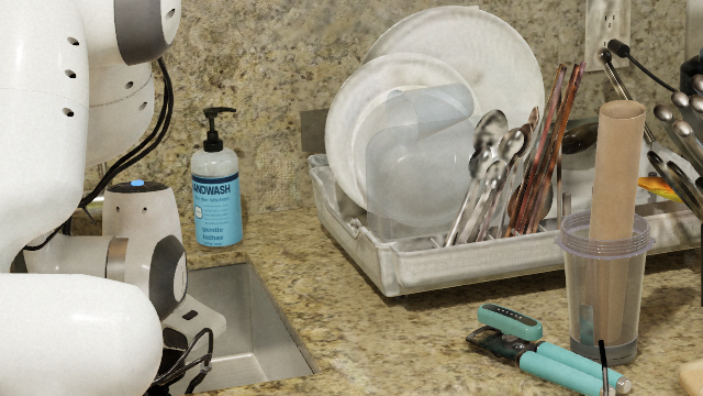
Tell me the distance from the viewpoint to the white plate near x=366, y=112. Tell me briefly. The depth is 2.22 m.
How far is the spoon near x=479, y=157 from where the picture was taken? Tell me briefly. Looks like 2.03 m.
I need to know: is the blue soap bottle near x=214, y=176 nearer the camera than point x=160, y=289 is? No
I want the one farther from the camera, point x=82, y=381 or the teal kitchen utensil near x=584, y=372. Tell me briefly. The teal kitchen utensil near x=584, y=372 is further away.
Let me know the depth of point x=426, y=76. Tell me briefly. It's about 2.25 m away.
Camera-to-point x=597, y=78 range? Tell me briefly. About 2.48 m.
